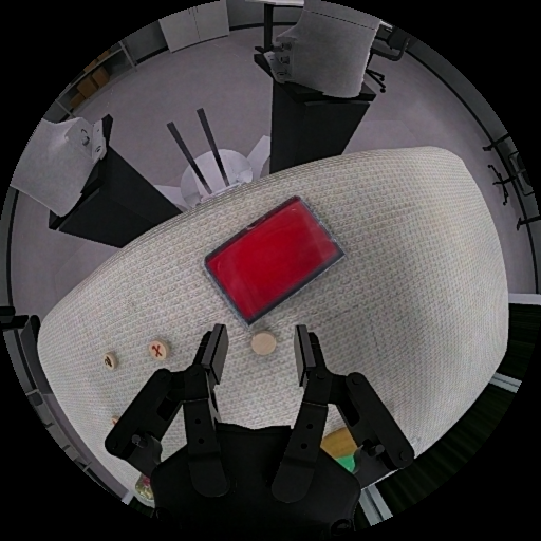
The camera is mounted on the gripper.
Which one is closer to the lens, the point at (333, 462) or the point at (96, 223), in this image?
Answer:
the point at (333, 462)
I'm trying to figure out if the point at (179, 395) or the point at (312, 118) is closer to the camera. Which?
Answer:
the point at (179, 395)
Depth reading at the point at (111, 206) (centimeters)?
Answer:
24.8 cm
For this image, is the point at (86, 201) less than 10 cm away from the camera? Return a boolean.
Answer:
false
From the camera's point of view, is the point at (213, 332) more than 25 cm away? Return a boolean.
Answer:
false
dist the point at (333, 462) to the point at (213, 332) (centimeters)?
Answer:
9.9 cm
